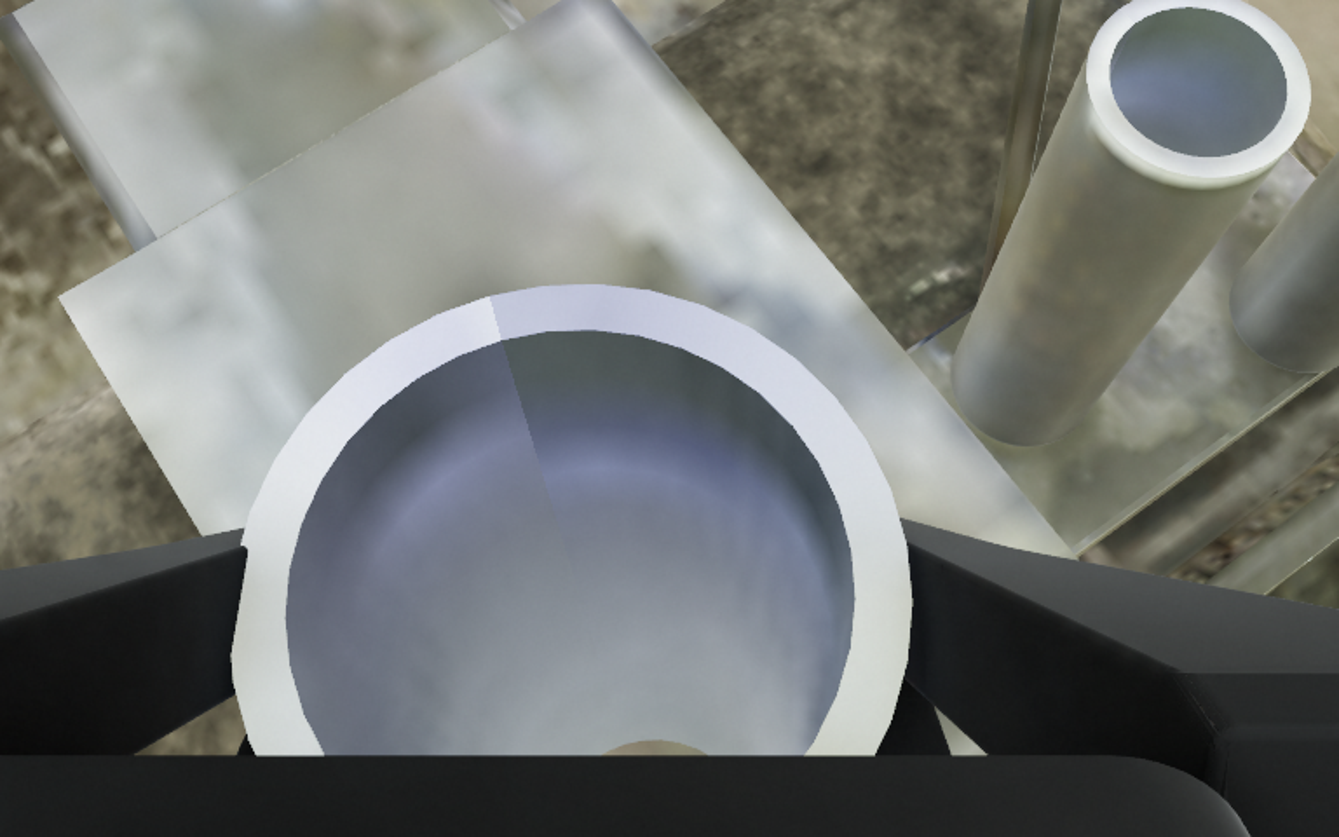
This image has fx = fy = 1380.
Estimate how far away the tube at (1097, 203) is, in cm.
33.2
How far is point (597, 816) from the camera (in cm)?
4.5
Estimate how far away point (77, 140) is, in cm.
42.7
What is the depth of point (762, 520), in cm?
11.9
